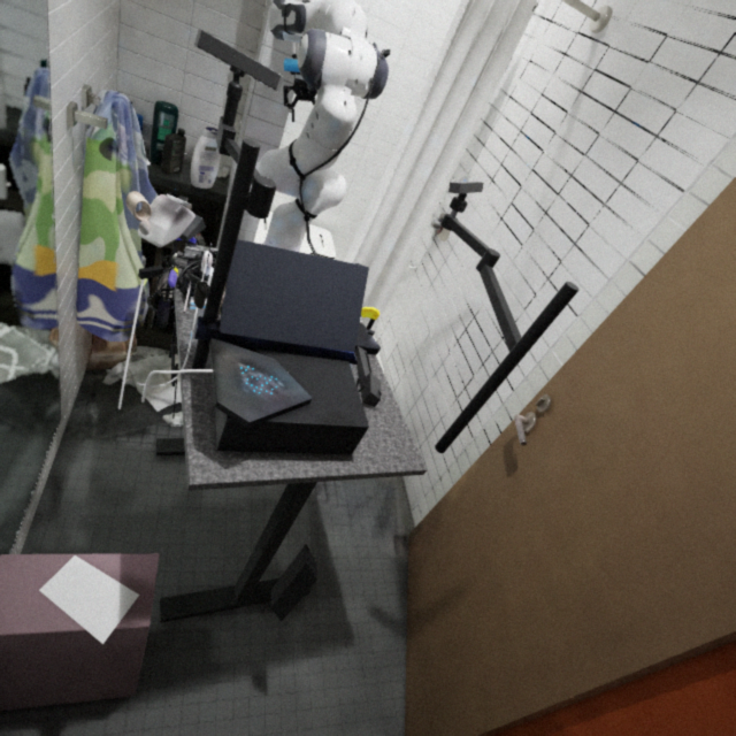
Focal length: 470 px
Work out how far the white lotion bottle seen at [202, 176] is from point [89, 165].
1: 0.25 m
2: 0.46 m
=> 2: 0.46 m
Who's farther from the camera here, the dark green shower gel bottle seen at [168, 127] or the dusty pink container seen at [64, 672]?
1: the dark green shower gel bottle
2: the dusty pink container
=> 1: the dark green shower gel bottle
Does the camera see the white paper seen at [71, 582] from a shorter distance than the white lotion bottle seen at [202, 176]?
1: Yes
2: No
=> 1: Yes
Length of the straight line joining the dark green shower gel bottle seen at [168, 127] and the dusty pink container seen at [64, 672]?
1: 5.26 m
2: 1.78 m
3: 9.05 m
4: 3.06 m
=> 2: 1.78 m
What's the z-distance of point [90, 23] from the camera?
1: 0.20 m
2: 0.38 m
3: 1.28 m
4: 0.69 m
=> 3: 1.28 m
